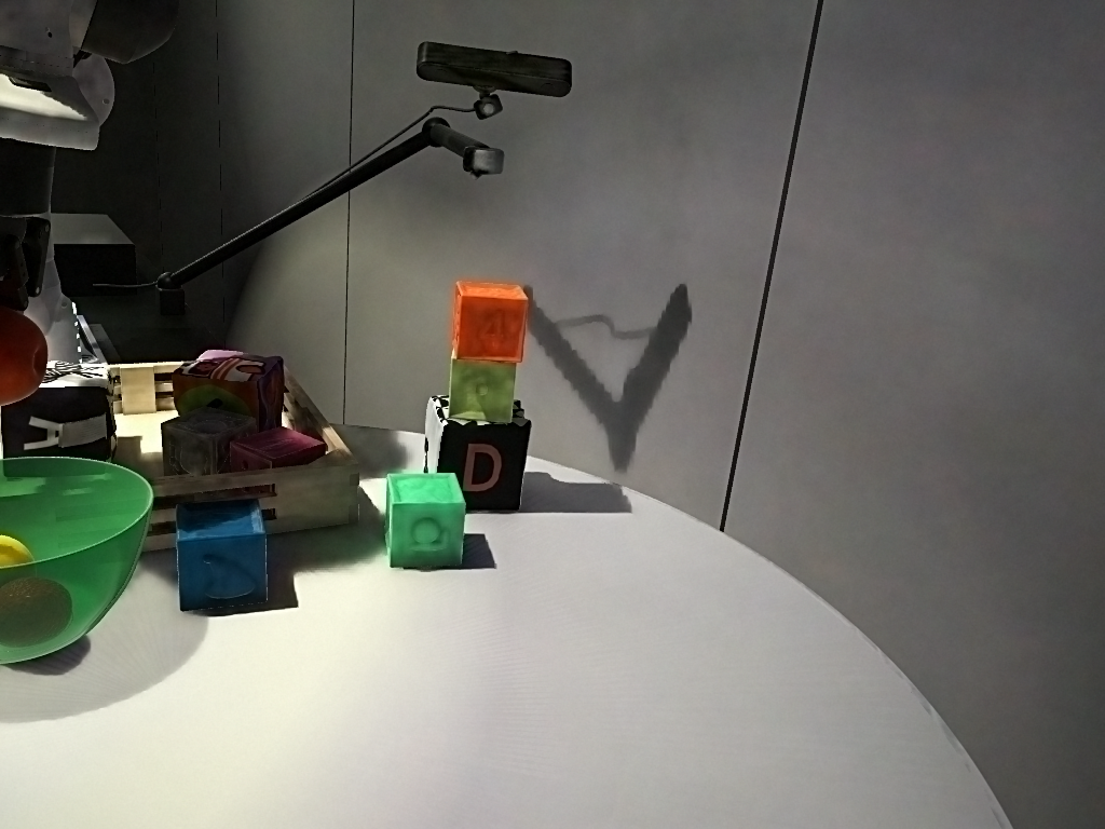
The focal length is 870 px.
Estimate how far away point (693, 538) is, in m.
0.743
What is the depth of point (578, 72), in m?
1.383
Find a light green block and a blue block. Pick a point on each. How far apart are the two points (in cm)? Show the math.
Light green block: pixel (474, 393), depth ≈ 72.3 cm
Blue block: pixel (237, 531), depth ≈ 57.4 cm
Gap across the image ≈ 17.1 cm
Depth gap = 72.3 − 57.4 = 14.9 cm
Total distance = √(gap across the image² + depth gap²) = √(17.1² + 14.9²) = 22.7 cm
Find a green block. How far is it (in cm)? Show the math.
Location: (438, 512)
Opposite edges: (425, 472), (425, 566)
Apparent span = 566 − 472 = 94 px
Real span ≈ 7.4 cm
Distance from the camera = focal length × real span / apparent span = 870 × 7.4 / 94 = 68.5 cm
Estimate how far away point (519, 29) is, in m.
1.520
